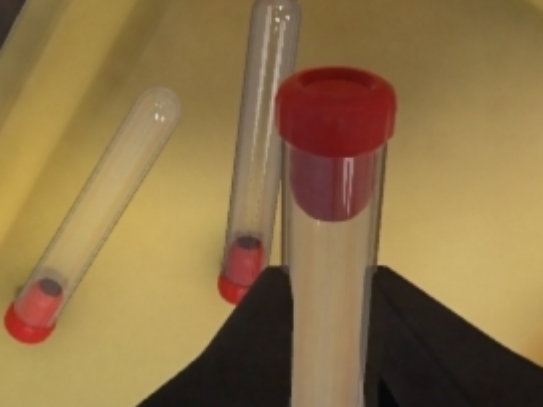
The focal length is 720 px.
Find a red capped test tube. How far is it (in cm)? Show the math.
Position in the image: (40, 292)
Edge pixels: (79, 195), (118, 219)
Size in pixels = sqrt((118 - 79)**2 + (219 - 195)**2) = 46 px
Real size ~ 1.1 cm
Depth = focal length * real size / size in pixels = 720 * 1.1 / 46 = 17.2 cm
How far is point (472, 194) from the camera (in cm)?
18.4
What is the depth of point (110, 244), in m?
0.194
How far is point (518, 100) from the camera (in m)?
0.173
